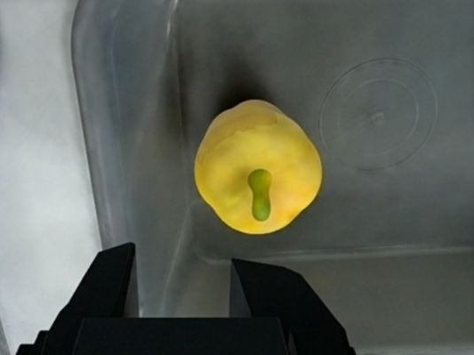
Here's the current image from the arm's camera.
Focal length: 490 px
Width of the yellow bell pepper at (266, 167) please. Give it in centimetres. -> 4.7
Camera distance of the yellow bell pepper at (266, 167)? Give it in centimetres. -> 18.9
